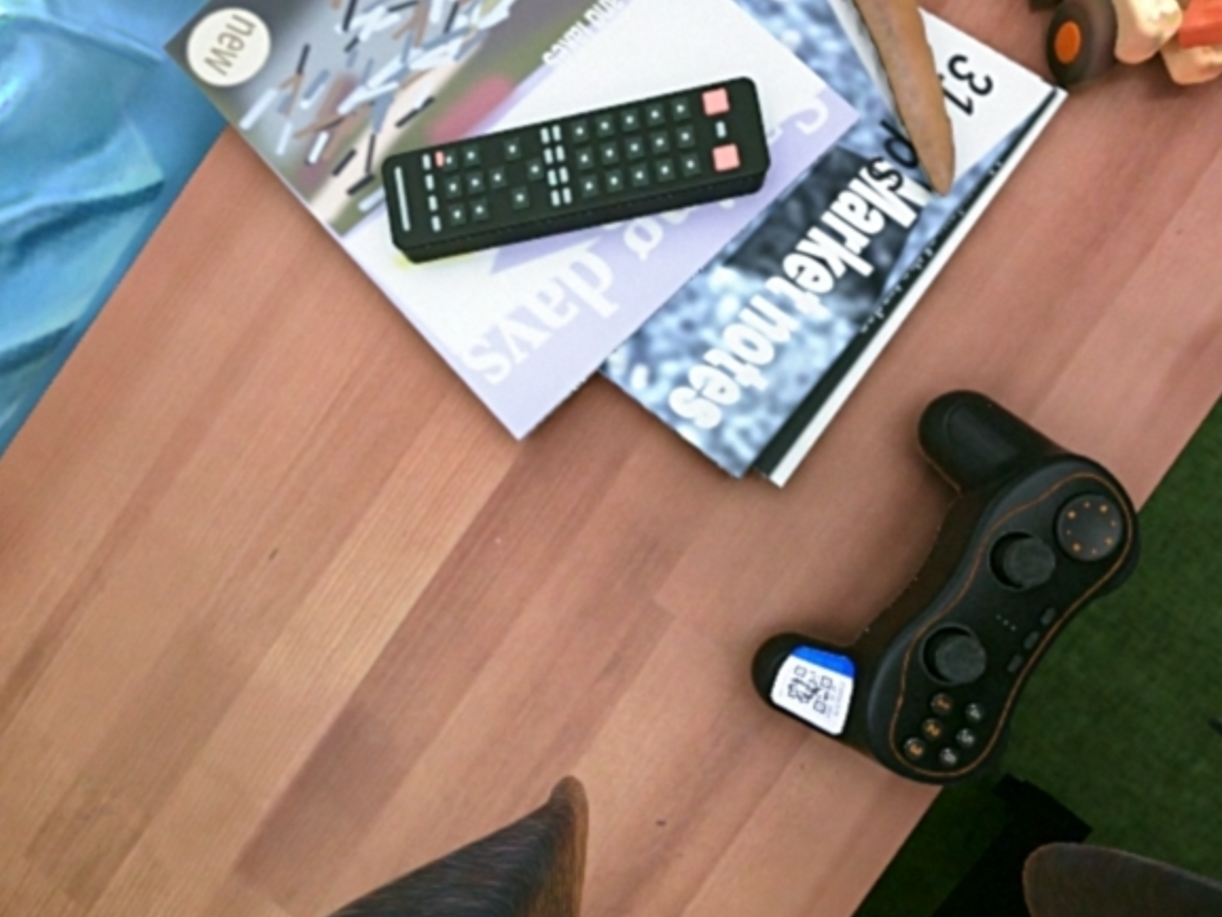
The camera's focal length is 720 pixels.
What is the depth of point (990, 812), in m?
0.727
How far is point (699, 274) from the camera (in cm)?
31.4
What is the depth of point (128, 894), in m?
0.339
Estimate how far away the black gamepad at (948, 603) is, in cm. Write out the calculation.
True size ≈ 13.7 cm
Opposite edges: (849, 748), (1060, 444)
Size in pixels = √((1060 - 849)² + (748 - 444)²) = 370 px
Distance = focal length × true size / size in pixels = 720 × 13.7 / 370 = 26.7 cm
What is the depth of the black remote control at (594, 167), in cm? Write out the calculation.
True size ≈ 16.0 cm
Opposite edges: (387, 212), (764, 131)
Size in pixels = √((764 - 387)² + (212 - 131)²) = 386 px
Distance = focal length × true size / size in pixels = 720 × 16.0 / 386 = 29.8 cm
